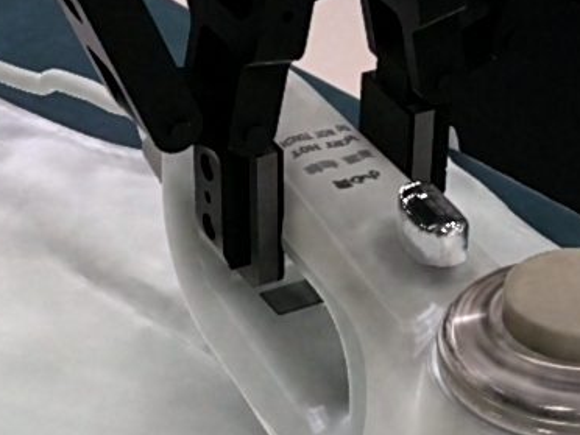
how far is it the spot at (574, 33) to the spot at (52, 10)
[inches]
7.1 in
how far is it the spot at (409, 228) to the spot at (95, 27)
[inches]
3.1 in
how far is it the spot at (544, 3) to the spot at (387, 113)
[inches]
1.7 in
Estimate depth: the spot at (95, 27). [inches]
18.2 in
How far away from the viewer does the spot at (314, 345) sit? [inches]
21.4 in
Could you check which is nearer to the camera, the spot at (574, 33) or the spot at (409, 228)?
the spot at (409, 228)
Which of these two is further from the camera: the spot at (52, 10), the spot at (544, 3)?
the spot at (52, 10)
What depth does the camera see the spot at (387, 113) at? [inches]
20.7 in
